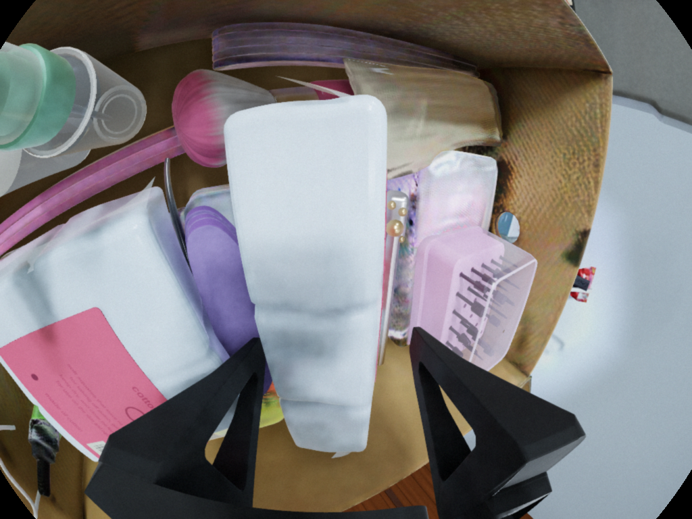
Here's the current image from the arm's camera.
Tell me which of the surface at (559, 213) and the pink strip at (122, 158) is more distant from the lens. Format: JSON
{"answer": "surface at (559, 213)"}

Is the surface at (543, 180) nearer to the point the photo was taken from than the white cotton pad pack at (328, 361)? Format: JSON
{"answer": false}

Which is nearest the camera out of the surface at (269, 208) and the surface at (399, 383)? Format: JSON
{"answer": "surface at (269, 208)"}

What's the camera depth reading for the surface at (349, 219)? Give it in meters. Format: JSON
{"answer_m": 0.059}

